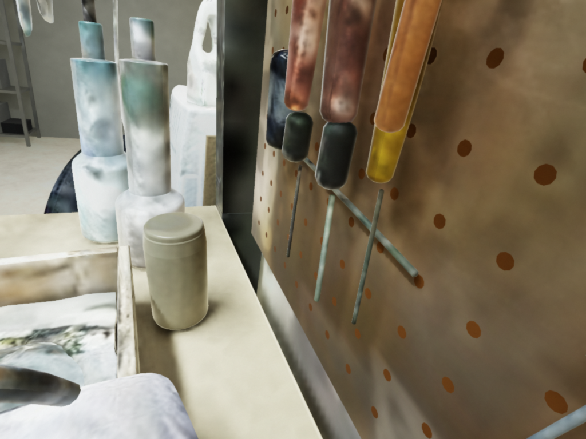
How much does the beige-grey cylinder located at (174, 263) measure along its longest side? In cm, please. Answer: 6.8
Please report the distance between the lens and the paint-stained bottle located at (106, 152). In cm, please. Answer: 25.1
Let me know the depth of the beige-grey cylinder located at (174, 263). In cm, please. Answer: 16.9
